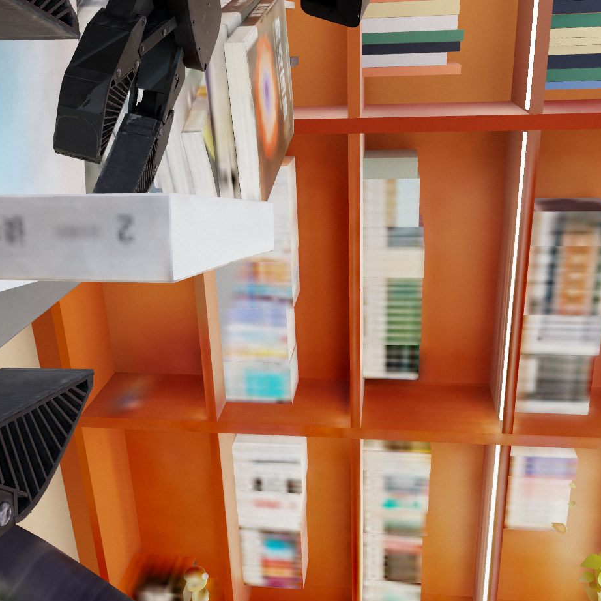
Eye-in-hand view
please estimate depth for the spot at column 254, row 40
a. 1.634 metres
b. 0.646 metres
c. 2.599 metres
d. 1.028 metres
b
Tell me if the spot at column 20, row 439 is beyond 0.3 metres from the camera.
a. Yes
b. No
b
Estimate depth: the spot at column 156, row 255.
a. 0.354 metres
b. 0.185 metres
b
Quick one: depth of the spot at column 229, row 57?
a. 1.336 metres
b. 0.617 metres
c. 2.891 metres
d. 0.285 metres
b
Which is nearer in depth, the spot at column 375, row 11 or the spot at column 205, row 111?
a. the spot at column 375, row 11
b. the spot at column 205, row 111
b
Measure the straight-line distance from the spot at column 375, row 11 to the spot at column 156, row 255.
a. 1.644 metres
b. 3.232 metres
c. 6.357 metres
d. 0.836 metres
a
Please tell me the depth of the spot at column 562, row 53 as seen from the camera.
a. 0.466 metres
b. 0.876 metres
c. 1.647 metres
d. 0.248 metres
c
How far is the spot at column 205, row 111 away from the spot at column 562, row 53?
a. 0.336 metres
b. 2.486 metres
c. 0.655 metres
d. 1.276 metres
d
